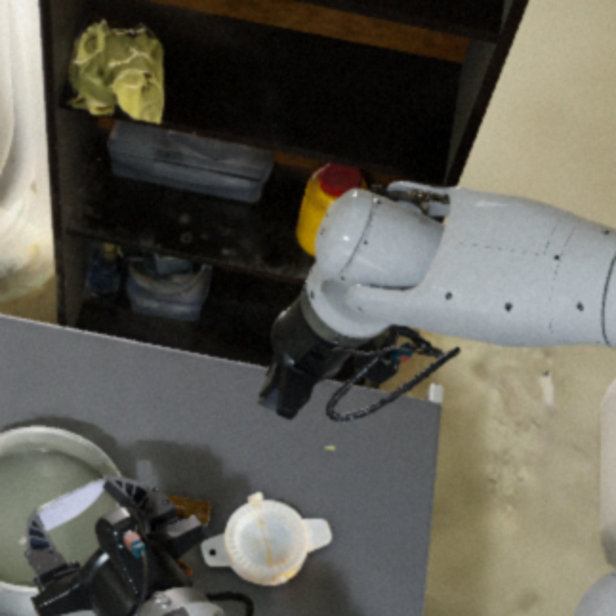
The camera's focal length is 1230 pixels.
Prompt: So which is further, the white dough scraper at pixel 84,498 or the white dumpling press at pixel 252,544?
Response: the white dumpling press

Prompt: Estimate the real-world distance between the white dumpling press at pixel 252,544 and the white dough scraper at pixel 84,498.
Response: 0.266 m

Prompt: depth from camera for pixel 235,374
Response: 1.405 m

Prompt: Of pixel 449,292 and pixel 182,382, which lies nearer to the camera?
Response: pixel 449,292

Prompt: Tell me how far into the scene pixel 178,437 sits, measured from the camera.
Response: 1.347 m

